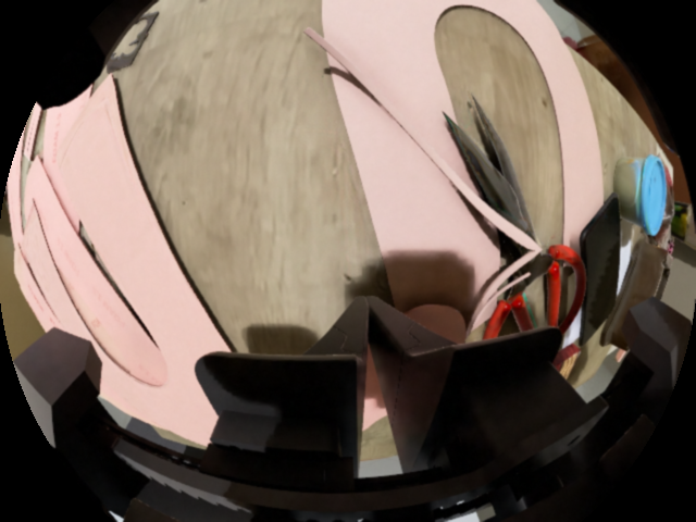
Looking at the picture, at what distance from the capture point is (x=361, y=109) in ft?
0.306

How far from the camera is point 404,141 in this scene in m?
0.100

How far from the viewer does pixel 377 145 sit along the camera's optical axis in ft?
0.327

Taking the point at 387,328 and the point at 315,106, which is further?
the point at 315,106

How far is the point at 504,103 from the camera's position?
9.6 centimetres

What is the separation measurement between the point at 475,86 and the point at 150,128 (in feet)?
0.577

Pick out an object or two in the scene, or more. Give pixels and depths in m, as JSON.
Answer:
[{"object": "black smartphone", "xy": [603, 258], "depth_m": 0.130}, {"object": "pink foam offcut sheet", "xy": [119, 325], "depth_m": 0.118}, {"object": "red handled scissors", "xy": [533, 265], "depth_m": 0.120}, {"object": "thin pink foam trimming", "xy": [327, 47], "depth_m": 0.071}]

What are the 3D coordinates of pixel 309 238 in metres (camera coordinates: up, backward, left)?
(0.011, -0.114, 0.019)

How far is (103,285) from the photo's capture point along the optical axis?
4.19 inches

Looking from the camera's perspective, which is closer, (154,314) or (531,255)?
(531,255)

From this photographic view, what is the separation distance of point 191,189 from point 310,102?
0.235 ft

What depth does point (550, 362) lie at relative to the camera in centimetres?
3.6

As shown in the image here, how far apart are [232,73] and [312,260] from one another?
10.5 centimetres

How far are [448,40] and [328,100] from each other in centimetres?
7.7

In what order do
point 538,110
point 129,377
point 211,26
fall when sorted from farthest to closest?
point 129,377
point 538,110
point 211,26

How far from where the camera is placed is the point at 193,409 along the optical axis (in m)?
0.147

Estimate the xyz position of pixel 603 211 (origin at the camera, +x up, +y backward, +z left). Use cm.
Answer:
(4.1, -11.5, -21.0)

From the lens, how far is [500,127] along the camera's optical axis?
101mm
